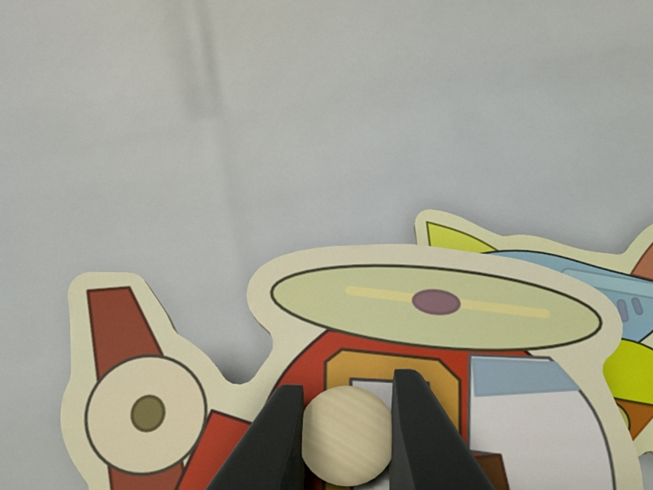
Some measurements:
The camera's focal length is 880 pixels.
<question>From the camera's point of view, which is nearer: the spot at (321, 162) or the spot at (526, 277)?</question>
<answer>The spot at (526, 277)</answer>
<question>Distance of the spot at (148, 405) from the lens?</question>
<answer>Approximately 12.1 centimetres</answer>
<question>How far is the spot at (277, 458) from me, looking through this camera?</question>
<answer>Approximately 9.0 centimetres</answer>
<question>Quick sanity check: the spot at (120, 231) more than 26 centimetres out from the camera?</question>
<answer>No</answer>
<question>Of the spot at (448, 193) and the spot at (142, 435), is the latter farther from the camera?</question>
<answer>No</answer>
<question>dist the spot at (277, 458) to the spot at (321, 162)?</question>
<answer>Approximately 11.4 centimetres</answer>
